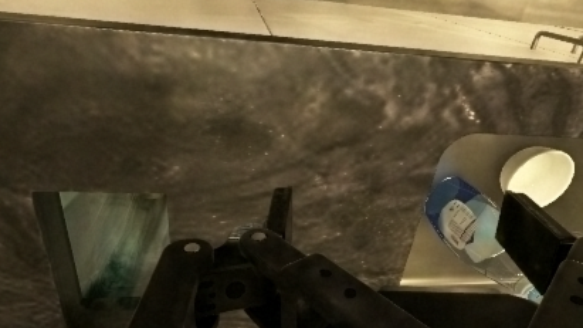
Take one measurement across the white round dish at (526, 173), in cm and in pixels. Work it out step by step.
Actual size: about 11.6 cm
Opposite edges: (506, 163), (568, 185)
Apparent size = sqrt((568 - 506)^2 + (185 - 163)^2) = 66 px
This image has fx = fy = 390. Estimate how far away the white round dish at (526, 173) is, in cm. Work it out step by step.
Depth = focal length * actual size / apparent size = 390 * 11.6 / 66 = 68.5 cm
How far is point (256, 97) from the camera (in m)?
0.411
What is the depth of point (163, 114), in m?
0.405
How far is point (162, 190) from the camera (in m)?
0.450
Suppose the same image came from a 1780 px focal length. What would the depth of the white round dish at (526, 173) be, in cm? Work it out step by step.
Depth = focal length * actual size / apparent size = 1780 * 11.6 / 66 = 312.8 cm
